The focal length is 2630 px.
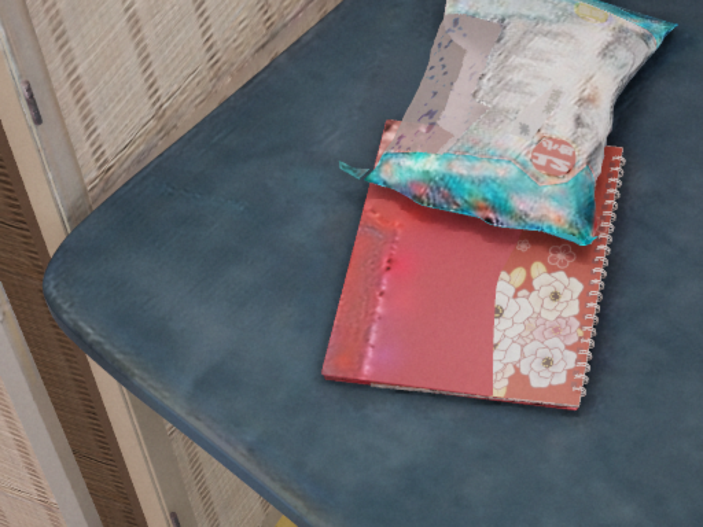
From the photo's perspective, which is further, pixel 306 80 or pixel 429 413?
pixel 306 80

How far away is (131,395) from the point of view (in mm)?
2110

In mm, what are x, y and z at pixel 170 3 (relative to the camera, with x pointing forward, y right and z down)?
(1884, -129, -186)

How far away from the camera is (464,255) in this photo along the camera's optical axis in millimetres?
1815

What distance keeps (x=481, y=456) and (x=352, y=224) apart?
0.207 meters

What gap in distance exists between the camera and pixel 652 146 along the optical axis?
1858mm

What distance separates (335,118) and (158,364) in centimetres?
23.1

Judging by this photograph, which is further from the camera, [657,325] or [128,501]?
[128,501]

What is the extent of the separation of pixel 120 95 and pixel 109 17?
8.0 cm

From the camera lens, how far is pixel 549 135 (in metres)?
1.814

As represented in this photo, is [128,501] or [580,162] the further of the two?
[128,501]

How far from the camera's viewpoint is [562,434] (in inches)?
68.68

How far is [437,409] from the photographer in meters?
1.763

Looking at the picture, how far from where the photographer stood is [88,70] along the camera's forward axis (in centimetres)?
182.7

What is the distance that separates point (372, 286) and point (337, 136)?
0.136 metres

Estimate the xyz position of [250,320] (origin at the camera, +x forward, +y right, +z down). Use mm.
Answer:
(1815, -70, 39)

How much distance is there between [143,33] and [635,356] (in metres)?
0.418

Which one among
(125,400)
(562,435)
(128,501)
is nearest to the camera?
(562,435)

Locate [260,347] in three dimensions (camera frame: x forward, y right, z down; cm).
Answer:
(180.2, -6.2, 5.8)

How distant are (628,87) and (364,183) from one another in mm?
203

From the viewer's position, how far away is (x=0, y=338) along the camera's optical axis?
1.902 metres

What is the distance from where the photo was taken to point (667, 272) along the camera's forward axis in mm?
1802

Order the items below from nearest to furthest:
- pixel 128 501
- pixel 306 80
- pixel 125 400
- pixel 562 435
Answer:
pixel 562 435, pixel 306 80, pixel 125 400, pixel 128 501
